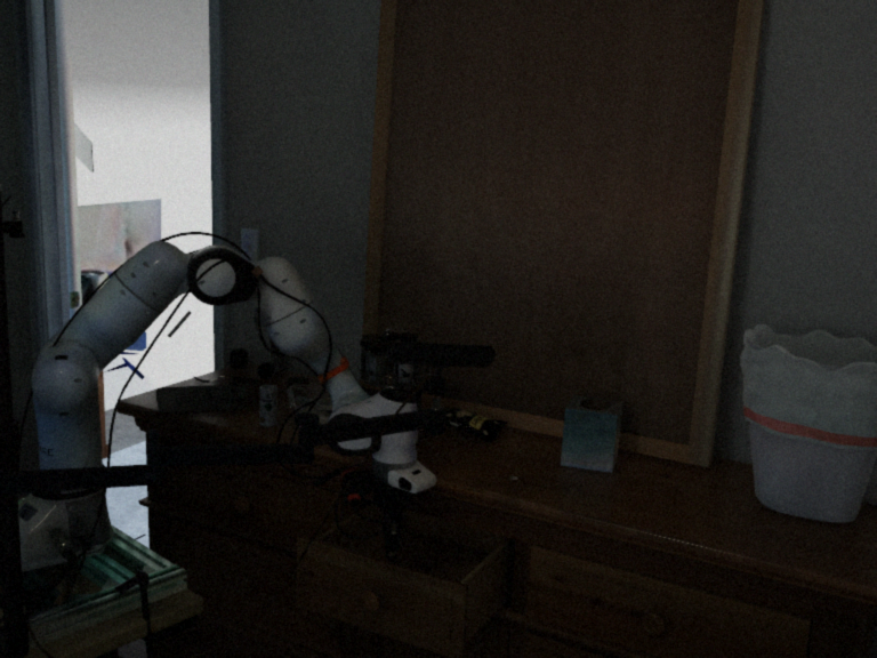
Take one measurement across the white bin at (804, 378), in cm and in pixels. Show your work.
True size: about 37.8 cm
Edge pixels: (808, 332), (808, 518)
Size in pixels = 518 - 332 = 186 px
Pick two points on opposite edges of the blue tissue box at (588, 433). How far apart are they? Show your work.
True size: about 12.5 cm
Edge pixels: (563, 430), (619, 437)
Size in pixels = sqrt((619 - 563)^2 + (437 - 430)^2) = 56 px
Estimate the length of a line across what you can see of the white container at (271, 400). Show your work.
True size: about 9.8 cm
Edge pixels: (268, 385), (268, 426)
Size in pixels = 426 - 385 = 41 px
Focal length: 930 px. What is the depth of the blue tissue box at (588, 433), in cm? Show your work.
Depth = focal length * true size / size in pixels = 930 * 12.5 / 56 = 207.6 cm
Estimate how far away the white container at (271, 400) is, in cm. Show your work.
Depth = focal length * true size / size in pixels = 930 * 9.8 / 41 = 222.3 cm
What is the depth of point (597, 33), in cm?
205.5
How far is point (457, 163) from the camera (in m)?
2.258
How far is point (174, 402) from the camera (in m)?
2.309
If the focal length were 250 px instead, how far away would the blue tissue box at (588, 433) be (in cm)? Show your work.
Depth = focal length * true size / size in pixels = 250 * 12.5 / 56 = 55.8 cm
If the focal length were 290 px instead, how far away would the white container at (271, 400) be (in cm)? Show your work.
Depth = focal length * true size / size in pixels = 290 * 9.8 / 41 = 69.3 cm
